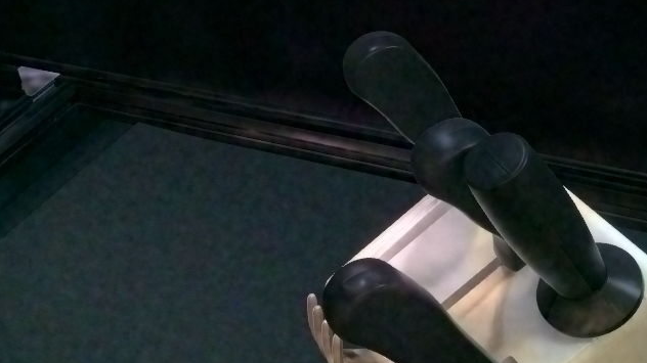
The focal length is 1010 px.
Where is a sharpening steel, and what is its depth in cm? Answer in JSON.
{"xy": [529, 223], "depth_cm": 20.2}
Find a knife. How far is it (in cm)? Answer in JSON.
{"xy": [382, 306], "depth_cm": 20.3}
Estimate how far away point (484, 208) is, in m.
0.20
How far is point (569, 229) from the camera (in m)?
0.21
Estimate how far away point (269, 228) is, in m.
0.48
